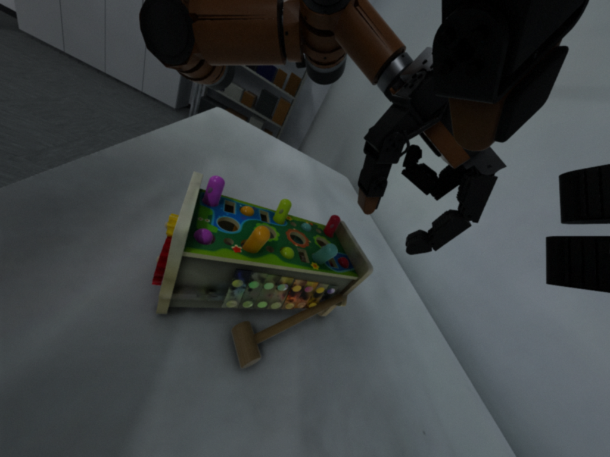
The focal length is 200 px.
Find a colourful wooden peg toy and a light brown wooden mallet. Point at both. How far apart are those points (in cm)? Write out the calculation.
Colourful wooden peg toy: pixel (207, 244), depth ≈ 20.3 cm
Light brown wooden mallet: pixel (247, 338), depth ≈ 23.9 cm
Offset in the image plane ≈ 11.9 cm
Depth offset = 23.9 − 20.3 = 3.6 cm
Total distance = √(offset in the image plane² + depth offset²) = √(11.9² + 3.6²) = 12.4 cm
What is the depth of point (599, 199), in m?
0.083
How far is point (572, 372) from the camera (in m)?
0.347
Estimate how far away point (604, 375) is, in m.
0.321
